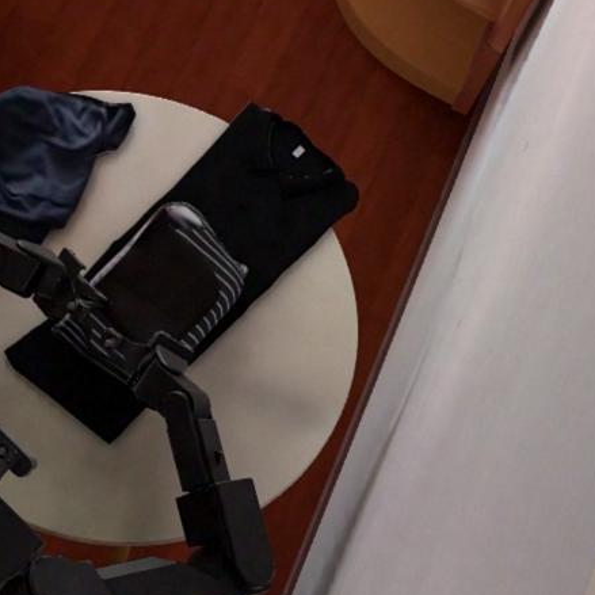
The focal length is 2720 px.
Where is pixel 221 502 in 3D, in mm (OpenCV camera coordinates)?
(-113, 305, 4048)

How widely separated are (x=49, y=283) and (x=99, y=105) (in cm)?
47.3

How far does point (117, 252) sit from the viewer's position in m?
4.51

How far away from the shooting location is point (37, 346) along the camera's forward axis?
4412 millimetres

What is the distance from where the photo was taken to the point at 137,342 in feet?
14.29

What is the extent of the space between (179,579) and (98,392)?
1.731ft

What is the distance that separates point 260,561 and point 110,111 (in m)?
0.93

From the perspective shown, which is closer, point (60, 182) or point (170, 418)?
point (170, 418)

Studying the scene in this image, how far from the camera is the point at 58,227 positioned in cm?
450.1

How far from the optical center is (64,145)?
4553mm

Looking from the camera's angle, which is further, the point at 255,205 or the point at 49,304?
the point at 255,205

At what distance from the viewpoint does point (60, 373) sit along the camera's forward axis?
14.442 feet

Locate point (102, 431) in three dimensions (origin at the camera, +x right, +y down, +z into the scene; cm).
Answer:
(-31.4, 21.6, 437.8)

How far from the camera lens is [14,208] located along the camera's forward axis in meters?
4.47

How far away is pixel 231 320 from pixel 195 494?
1.631 ft

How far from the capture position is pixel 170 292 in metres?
4.41

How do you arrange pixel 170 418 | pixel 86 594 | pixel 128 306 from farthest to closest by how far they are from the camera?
1. pixel 128 306
2. pixel 170 418
3. pixel 86 594
